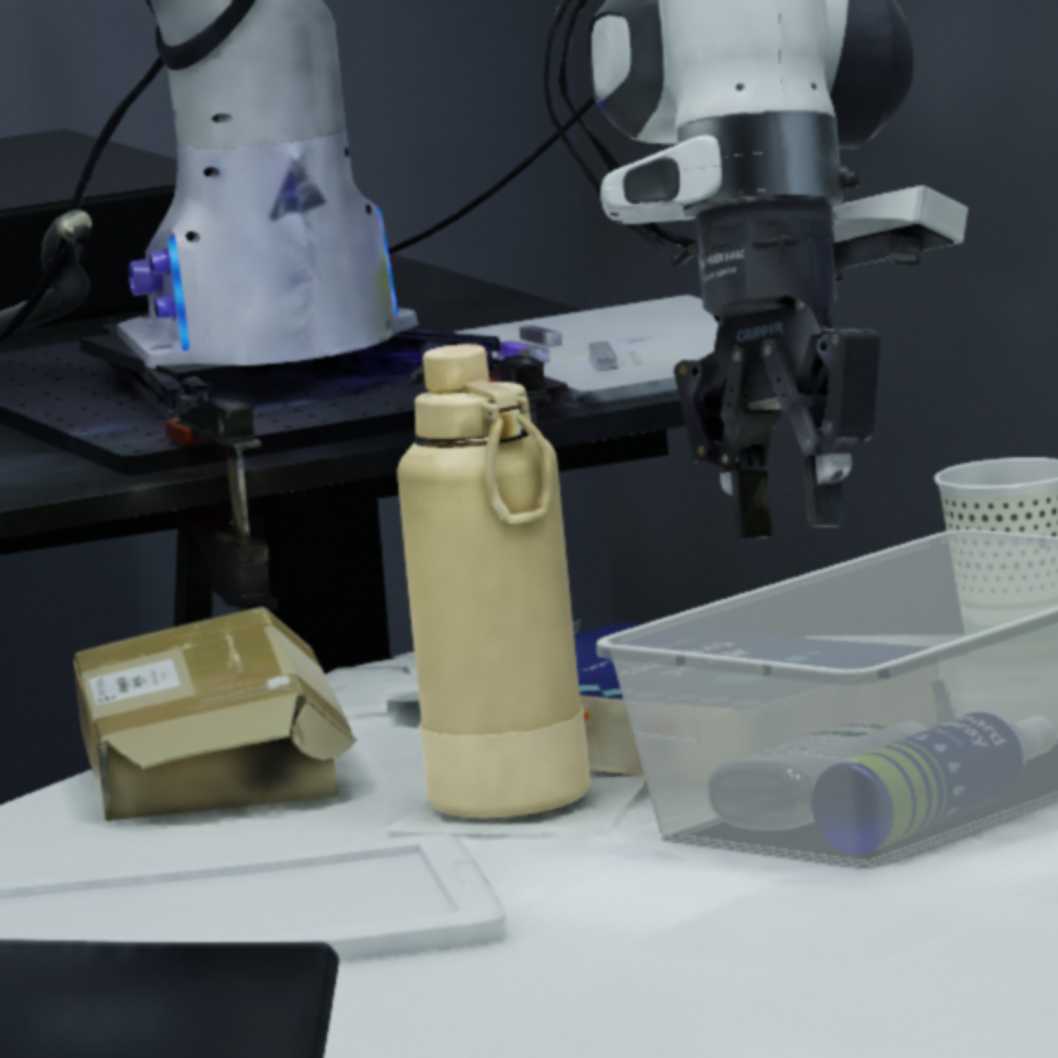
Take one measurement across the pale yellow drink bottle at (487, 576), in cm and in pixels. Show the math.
True size ≈ 21.4 cm
Opposite edges: (473, 437), (511, 815)
Size in the image = sqrt((511 - 473)^2 + (815 - 437)^2) = 380 px
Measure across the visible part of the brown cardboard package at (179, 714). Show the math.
True size ≈ 14.9 cm
Opposite edges: (81, 725), (335, 697)
Size in the image = sqrt((335 - 81)^2 + (725 - 697)^2) = 256 px
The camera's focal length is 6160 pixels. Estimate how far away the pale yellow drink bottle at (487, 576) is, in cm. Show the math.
Depth = focal length * true size / size in the image = 6160 * 21.4 / 380 = 346.9 cm
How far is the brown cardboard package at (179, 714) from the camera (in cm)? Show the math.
Depth = focal length * true size / size in the image = 6160 * 14.9 / 256 = 358.5 cm
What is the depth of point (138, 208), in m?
4.471
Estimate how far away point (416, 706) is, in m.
3.761
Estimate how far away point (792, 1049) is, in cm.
296.9
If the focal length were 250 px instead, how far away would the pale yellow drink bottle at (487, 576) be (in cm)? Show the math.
Depth = focal length * true size / size in the image = 250 * 21.4 / 380 = 14.1 cm
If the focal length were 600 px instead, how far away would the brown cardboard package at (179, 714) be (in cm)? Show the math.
Depth = focal length * true size / size in the image = 600 * 14.9 / 256 = 34.9 cm
